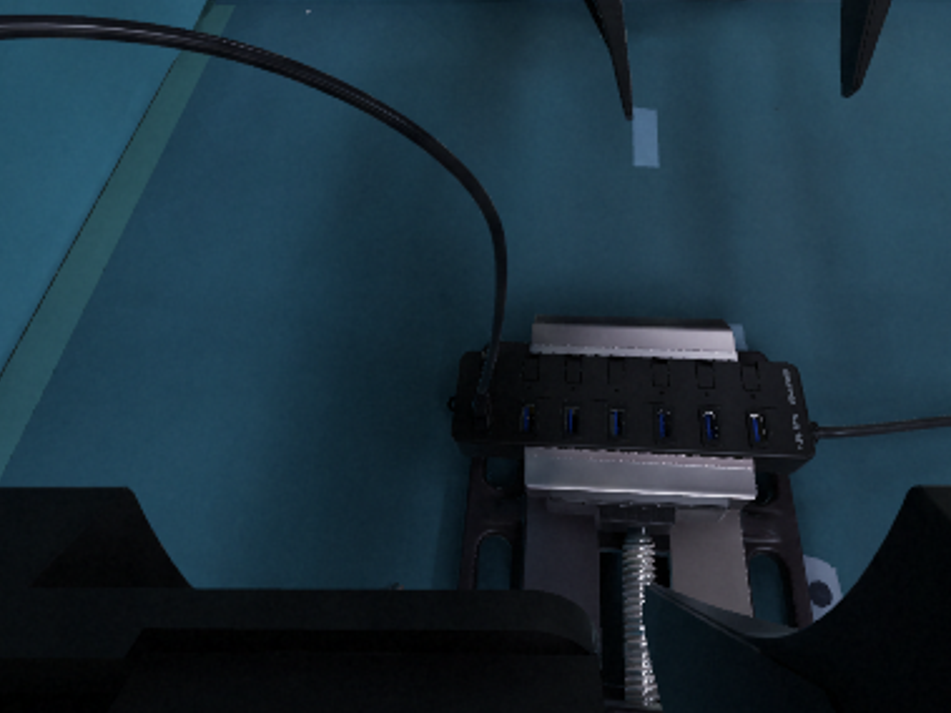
fingertips—the black usb hub at (x=573, y=402) distance?
(a) 13.5 centimeters
(b) 19.0 centimeters

a

left or right for the point at (x=796, y=101)
(a) right
(b) left

a

To center the gripper on the point at (x=593, y=588), go left or right?
(a) right
(b) left

a

4 centimeters forward along the gripper axis — would that still leave it short of the point at (x=593, y=588)?
(a) Yes
(b) No

a

How far in front of the end effector tip, along its axis, is the point at (x=796, y=101)?
(a) 36.4 centimeters
(b) 22.1 centimeters
(c) 98.6 centimeters
(d) 59.9 centimeters

a

Camera frame question: should the TCP go up or down to point at the point at (x=796, y=101)?
(a) down
(b) up

b

